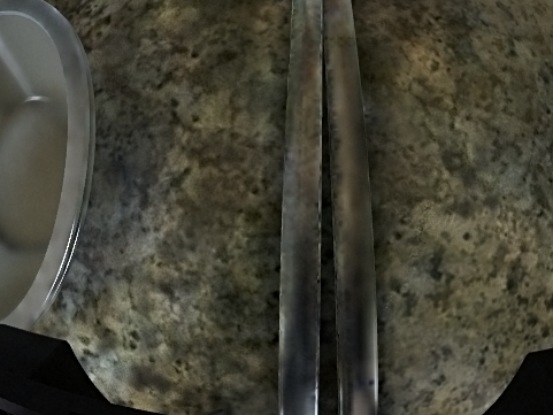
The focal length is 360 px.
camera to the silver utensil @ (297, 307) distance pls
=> The depth is 127 mm.
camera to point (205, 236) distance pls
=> The depth is 144 mm.
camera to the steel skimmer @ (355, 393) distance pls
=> The depth is 126 mm.
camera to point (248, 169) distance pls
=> The depth is 144 mm.
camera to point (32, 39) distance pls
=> The depth is 113 mm.
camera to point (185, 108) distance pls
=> The depth is 147 mm.
